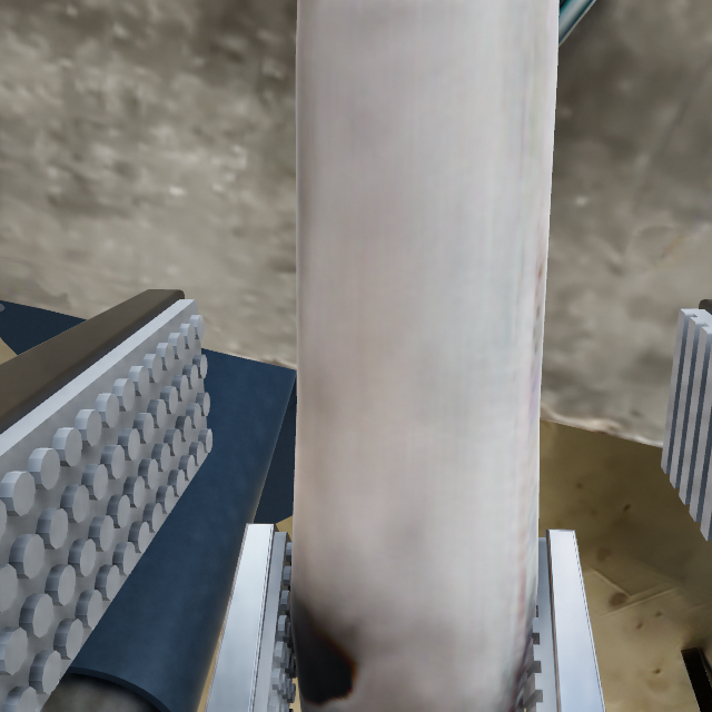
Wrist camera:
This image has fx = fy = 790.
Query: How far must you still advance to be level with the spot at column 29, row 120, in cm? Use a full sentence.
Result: Looking down the gripper's axis, the fingertips are behind the spot at column 29, row 120 by 7.8 cm.
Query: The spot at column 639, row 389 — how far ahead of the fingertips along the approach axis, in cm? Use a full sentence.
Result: Measured along the approach axis, the fingertips are short of the spot at column 639, row 389 by 9.4 cm.
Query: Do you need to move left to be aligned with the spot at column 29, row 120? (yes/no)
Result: yes
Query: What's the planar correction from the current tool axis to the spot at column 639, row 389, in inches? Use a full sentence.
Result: Aligning the claw with the spot at column 639, row 389 in the gripper's own frame takes 2.1 in right and 1.4 in down.
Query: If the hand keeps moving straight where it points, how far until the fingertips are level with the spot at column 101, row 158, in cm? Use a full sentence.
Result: The forward distance from the fingertips along the gripper's pointing direction to the spot at column 101, row 158 is 8.0 cm.
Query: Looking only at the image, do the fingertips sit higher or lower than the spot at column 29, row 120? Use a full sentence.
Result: In the image, the fingertips appear lower than the spot at column 29, row 120.
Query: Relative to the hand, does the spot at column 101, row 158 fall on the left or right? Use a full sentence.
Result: To bring the tool in line with the spot at column 101, row 158, nudge it left.
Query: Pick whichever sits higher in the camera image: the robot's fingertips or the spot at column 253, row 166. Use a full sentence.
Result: The spot at column 253, row 166 is higher in the camera image.
